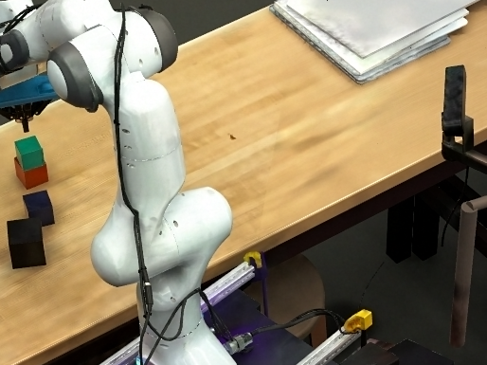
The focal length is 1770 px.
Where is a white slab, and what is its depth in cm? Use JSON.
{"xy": [441, 32], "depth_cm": 381.0}
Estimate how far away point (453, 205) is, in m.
4.402
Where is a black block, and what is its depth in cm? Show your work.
Position in the image: (31, 239)
Edge pixels: (23, 219), (29, 267)
Span in pixels = √((29 − 23)² + (267 − 219)²) = 48 px
True span ≈ 9.3 cm
Distance = focal length × true span / span in pixels = 1770 × 9.3 / 48 = 342.9 cm
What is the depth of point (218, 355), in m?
3.086
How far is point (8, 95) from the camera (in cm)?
327.1
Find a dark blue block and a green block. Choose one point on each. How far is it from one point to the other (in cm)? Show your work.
Dark blue block: pixel (31, 206), depth ≈ 346.6 cm
Green block: pixel (29, 154), depth ≈ 351.5 cm
Gap in the image plane ≈ 10.3 cm
Depth gap = 351.5 − 346.6 = 4.9 cm
Total distance = √(gap in the image plane² + depth gap²) = √(10.3² + 4.9²) = 11.4 cm
